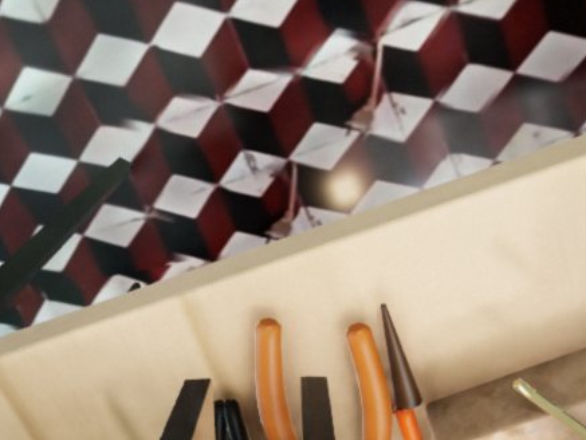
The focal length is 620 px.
What distance is point 66,388 from the camera at?

It's 228 mm away.

camera to the pliers seen at 271,423 longer than camera to point 166,208? (yes/no)

No.

Checking: how far is point 440,334 from my camera right now?

Looks like 216 mm.

Which of these two is further from the camera: point 236,12, point 156,436?

That would be point 236,12.

please estimate depth for point 455,309

The camera is 213 mm from point 455,309.

